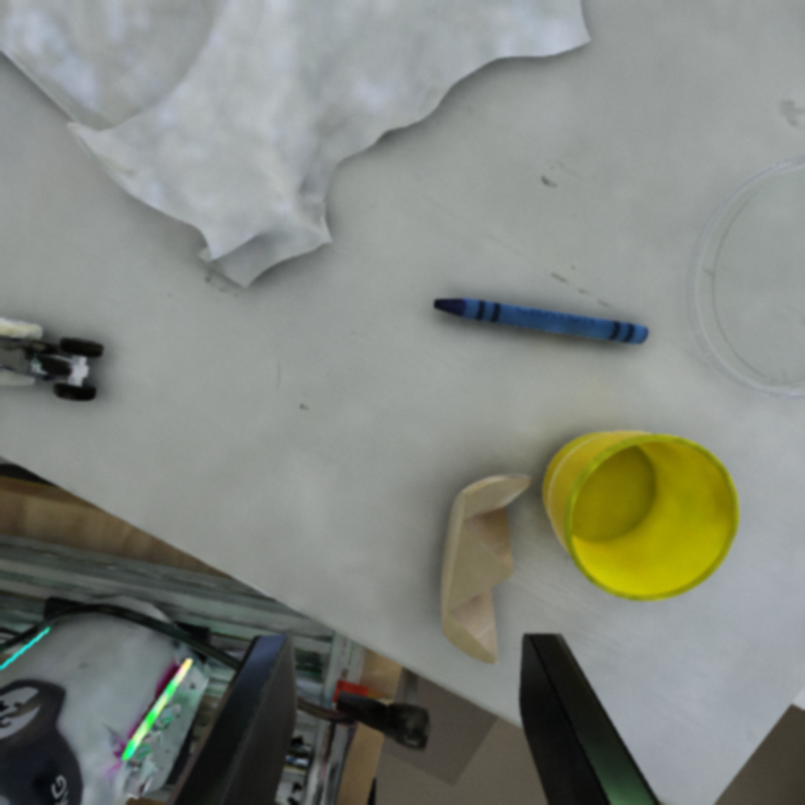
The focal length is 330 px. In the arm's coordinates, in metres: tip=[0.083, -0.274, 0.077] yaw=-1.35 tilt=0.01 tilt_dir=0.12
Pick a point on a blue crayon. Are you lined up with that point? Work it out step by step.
Blue crayon: at (508, 313)
Going straight down, the gripper lands at: (405, 515)
Error right in the picture ≈ 0.040 m
Error up in the picture ≈ 0.085 m
Picture right, in the arm's axes = (cos(yaw), sin(yaw)) = (cos(-1.35), sin(-1.35)) = (0.219, -0.976)
Picture up, in the arm's axes = (-sin(yaw), cos(yaw)) = (0.976, 0.219)
Move = error right × picture right + error up × picture up = 0.040 × (0.219, -0.976) + 0.085 × (0.976, 0.219) = (0.092, -0.020) m
New position = tip + move = (0.083, -0.274) + (0.092, -0.020) = (0.175, -0.294) m
Length of the move = √(0.092² + (-0.020)²) = 0.094 m
Lined up (within 0.02 m)? 0.094 ≥ 0.02, so no
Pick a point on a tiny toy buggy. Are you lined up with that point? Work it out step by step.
Tiny toy buggy: at (14, 365)
Going straight down, the gripper lands at: (405, 515)
Error right in the picture ≈ -0.149 m
Error up in the picture ≈ 0.066 m
Picture right, in the arm's axes = (cos(yaw), sin(yaw)) = (cos(-1.35), sin(-1.35)) = (0.219, -0.976)
Picture up, in the arm's axes = (-sin(yaw), cos(yaw)) = (0.976, 0.219)
Move = error right × picture right + error up × picture up = -0.149 × (0.219, -0.976) + 0.066 × (0.976, 0.219) = (0.032, 0.160) m
New position = tip + move = (0.083, -0.274) + (0.032, 0.160) = (0.115, -0.114) m
Length of the move = √(0.032² + 0.160²) = 0.163 m
Lined up (within 0.02 m)? 0.163 ≥ 0.02, so no
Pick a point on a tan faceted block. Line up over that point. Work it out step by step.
Tan faceted block: at (469, 585)
Going straight down, the gripper lands at: (405, 515)
Error right in the picture ≈ 0.023 m
Error up in the picture ≈ -0.015 m
Picture right, in the arm's axes = (cos(yaw), sin(yaw)) = (cos(-1.35), sin(-1.35)) = (0.219, -0.976)
Picture up, in the arm's axes = (-sin(yaw), cos(yaw)) = (0.976, 0.219)
Move = error right × picture right + error up × picture up = 0.023 × (0.219, -0.976) + (-0.015) × (0.976, 0.219) = (-0.010, -0.026) m
New position = tip + move = (0.083, -0.274) + (-0.010, -0.026) = (0.073, -0.300) m
Length of the move = √((-0.010)² + (-0.026)²) = 0.028 m
Lined up before the move (within 0.02 m)? 0.028 ≥ 0.02, so no
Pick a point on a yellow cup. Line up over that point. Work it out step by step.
Yellow cup: at (610, 518)
Going straight down, the gripper lands at: (405, 515)
Error right in the picture ≈ 0.088 m
Error up in the picture ≈ 0.001 m
Picture right, in the arm's axes = (cos(yaw), sin(yaw)) = (cos(-1.35), sin(-1.35)) = (0.219, -0.976)
Picture up, in the arm's axes = (-sin(yaw), cos(yaw)) = (0.976, 0.219)
Move = error right × picture right + error up × picture up = 0.088 × (0.219, -0.976) + 0.001 × (0.976, 0.219) = (0.020, -0.086) m
New position = tip + move = (0.083, -0.274) + (0.020, -0.086) = (0.103, -0.360) m
Length of the move = √(0.020² + (-0.086)²) = 0.088 m
Lined up before the move (within 0.02 m)? 0.088 ≥ 0.02, so no
